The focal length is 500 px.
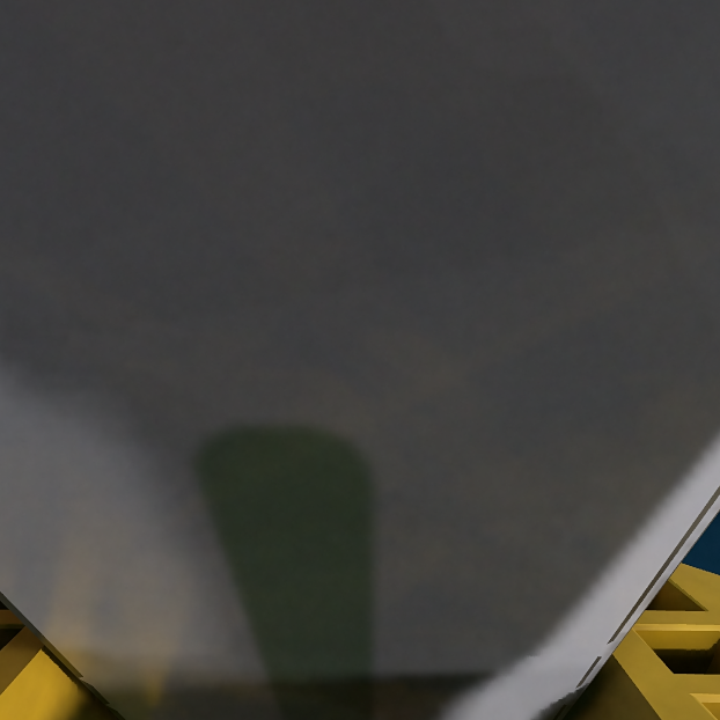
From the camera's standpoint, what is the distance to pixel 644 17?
1.8 centimetres

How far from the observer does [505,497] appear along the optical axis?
35 millimetres

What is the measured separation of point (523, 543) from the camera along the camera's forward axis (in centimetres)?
3.9

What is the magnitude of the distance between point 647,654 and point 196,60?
6.7 centimetres

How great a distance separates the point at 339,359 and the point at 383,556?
0.068 feet

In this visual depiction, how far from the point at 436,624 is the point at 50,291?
4.4cm

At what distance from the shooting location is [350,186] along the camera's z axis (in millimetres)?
21

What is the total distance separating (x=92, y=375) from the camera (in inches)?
1.10

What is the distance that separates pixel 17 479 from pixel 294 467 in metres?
0.02

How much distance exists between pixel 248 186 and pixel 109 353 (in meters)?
0.01

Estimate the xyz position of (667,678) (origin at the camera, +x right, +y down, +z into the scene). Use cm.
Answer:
(3.1, 3.2, 5.2)

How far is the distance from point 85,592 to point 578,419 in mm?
45

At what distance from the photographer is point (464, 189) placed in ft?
0.07

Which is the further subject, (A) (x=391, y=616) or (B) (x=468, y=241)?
(A) (x=391, y=616)

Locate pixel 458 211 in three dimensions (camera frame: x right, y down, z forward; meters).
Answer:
(0.004, -0.007, 0.022)

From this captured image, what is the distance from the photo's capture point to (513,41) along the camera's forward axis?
0.059ft

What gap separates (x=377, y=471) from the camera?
3.3 centimetres

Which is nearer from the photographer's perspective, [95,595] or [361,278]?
[361,278]

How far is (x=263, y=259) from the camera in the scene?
0.02 m

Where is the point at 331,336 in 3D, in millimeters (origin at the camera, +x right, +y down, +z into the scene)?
(-2, -1, 26)
